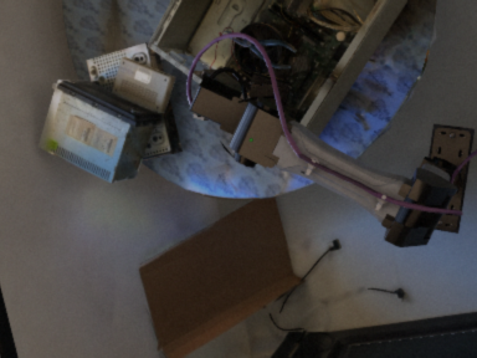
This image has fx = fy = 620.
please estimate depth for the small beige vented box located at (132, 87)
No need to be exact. 1.3m
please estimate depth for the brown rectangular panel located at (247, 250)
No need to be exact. 1.9m
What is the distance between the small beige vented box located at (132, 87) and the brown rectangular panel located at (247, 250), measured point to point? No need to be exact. 0.7m
